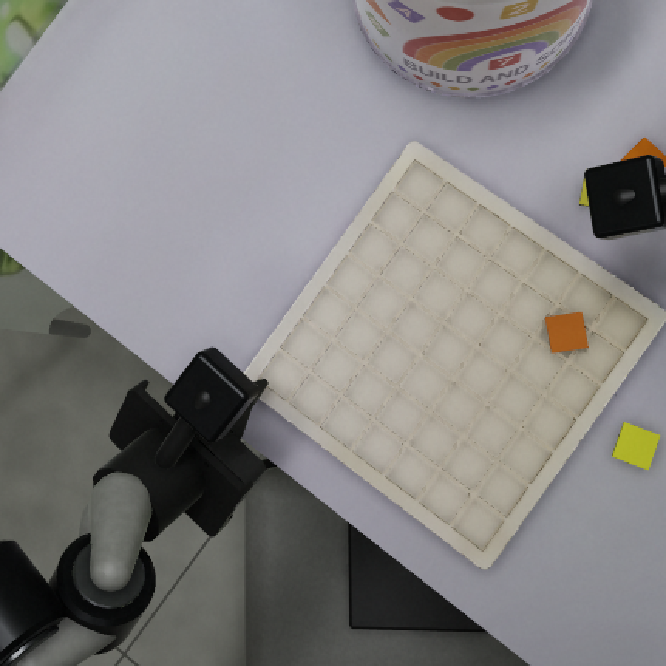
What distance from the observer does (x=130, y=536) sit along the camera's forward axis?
0.619m

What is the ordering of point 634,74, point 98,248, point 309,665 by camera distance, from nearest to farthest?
point 634,74 < point 98,248 < point 309,665

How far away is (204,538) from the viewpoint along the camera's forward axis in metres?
1.536

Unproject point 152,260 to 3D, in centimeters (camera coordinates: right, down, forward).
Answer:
(-13.9, -5.6, 79.9)

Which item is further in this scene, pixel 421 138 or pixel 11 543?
pixel 421 138

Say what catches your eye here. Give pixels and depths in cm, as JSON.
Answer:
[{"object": "grid board", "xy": [473, 294], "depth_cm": 75.8}, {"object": "yellow square tile", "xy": [629, 450], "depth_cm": 73.9}]

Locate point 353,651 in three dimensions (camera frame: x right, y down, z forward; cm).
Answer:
(2.4, 38.1, 129.5)

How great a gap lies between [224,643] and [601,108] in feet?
3.399

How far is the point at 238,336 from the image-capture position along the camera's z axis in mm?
787

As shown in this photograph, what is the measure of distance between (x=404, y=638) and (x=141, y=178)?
723 mm

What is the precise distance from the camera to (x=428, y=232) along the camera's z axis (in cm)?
76.9

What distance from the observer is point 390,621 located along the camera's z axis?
1.284 meters

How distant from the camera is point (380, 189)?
771 mm

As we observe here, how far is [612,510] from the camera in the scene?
0.744m

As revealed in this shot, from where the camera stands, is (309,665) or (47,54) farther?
(309,665)

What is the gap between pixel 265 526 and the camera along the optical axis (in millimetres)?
1318

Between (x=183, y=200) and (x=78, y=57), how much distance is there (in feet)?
0.481

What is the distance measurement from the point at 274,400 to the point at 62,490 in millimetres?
891
